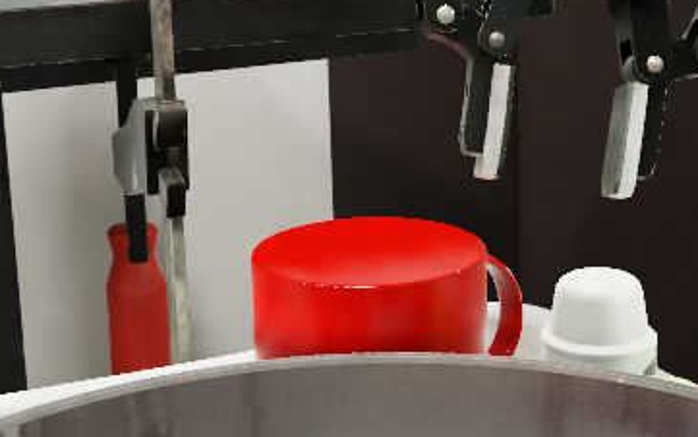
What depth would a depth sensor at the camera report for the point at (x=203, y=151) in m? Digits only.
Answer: 1.98
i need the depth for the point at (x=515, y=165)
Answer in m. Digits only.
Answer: 1.44
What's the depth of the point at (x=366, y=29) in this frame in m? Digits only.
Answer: 0.70
